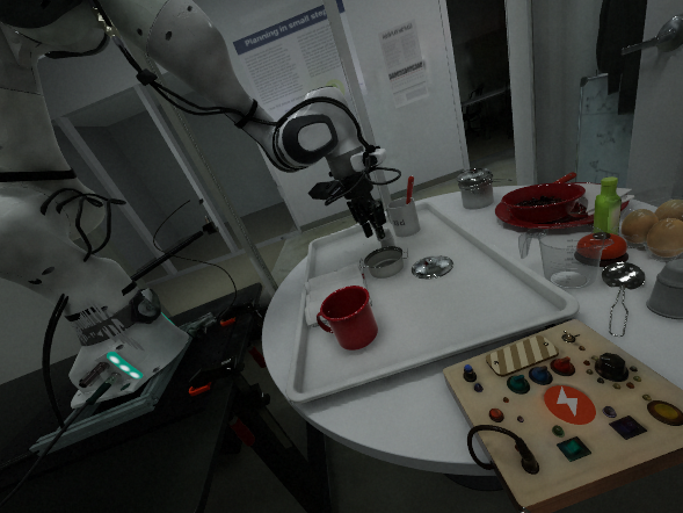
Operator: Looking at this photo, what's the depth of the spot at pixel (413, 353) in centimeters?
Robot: 41.9 centimeters
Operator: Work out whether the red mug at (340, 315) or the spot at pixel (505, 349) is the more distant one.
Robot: the red mug at (340, 315)
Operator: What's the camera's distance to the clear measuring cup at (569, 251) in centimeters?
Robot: 37.9 centimeters
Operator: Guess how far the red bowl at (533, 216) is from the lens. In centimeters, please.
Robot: 58.5 centimeters
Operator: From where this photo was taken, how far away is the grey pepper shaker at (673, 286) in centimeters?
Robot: 30.9 centimeters
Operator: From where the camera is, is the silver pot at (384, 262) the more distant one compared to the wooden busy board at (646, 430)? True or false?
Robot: true
